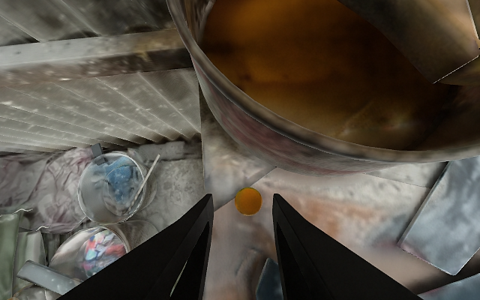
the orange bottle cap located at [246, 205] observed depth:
13.0 cm
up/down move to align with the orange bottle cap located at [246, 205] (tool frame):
1.2 cm down
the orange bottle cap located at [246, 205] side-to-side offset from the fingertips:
0.2 cm to the right
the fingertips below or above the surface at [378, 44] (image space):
below
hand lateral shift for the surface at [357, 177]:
7.5 cm to the right
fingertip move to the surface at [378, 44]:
9.3 cm to the right / 7.9 cm up / 7.3 cm forward
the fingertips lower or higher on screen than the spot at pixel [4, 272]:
higher
